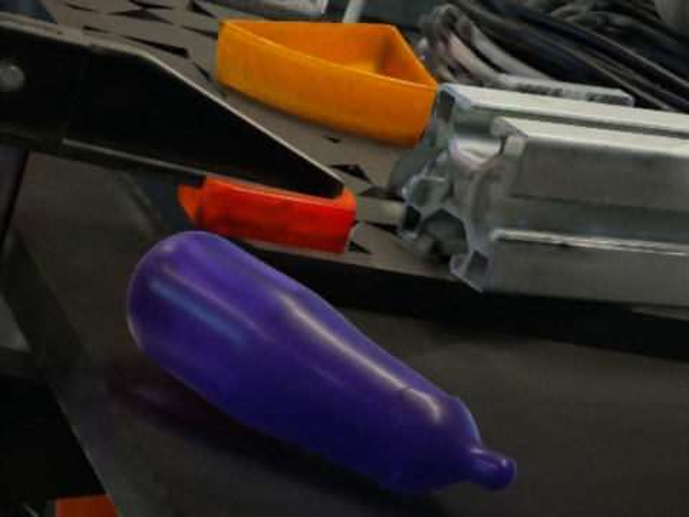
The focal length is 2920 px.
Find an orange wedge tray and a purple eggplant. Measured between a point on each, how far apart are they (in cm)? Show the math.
Orange wedge tray: at (335, 58), depth ≈ 84.4 cm
Purple eggplant: at (191, 325), depth ≈ 56.2 cm
Difference across the image ≈ 7.2 cm
Depth difference = 84.4 - 56.2 = 28.2 cm
Distance = sqrt(difference across the image^2 + depth difference^2) = sqrt(7.2^2 + 28.2^2) = 29.1 cm
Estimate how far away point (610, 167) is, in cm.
68.3
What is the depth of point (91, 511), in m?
0.685
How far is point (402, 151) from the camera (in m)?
0.795
